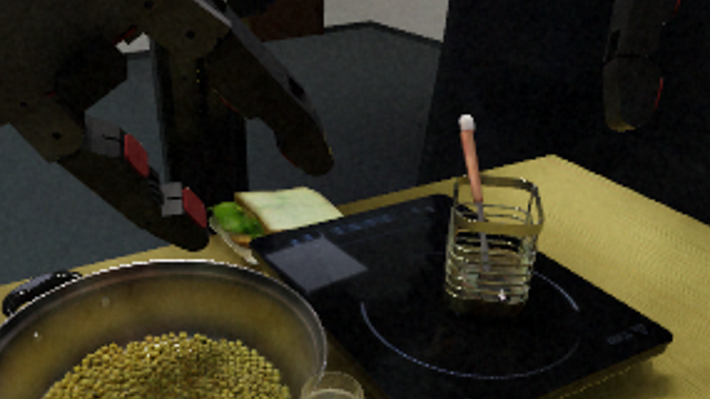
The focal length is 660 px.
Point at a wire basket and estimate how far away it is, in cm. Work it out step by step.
Pixel: (467, 300)
Edge pixels: (448, 240), (538, 250)
Span in pixels = √((538 − 448)² + (250 − 240)²) = 91 px
Actual span ≈ 7.7 cm
Depth = focal length × actual span ÷ span in pixels = 660 × 7.7 ÷ 91 = 55.8 cm
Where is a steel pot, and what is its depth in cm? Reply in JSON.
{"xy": [203, 298], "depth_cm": 64.4}
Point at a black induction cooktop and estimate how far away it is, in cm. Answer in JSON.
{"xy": [487, 367], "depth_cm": 55.1}
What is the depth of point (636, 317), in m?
0.613
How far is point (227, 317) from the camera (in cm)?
64.5
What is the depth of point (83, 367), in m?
0.604
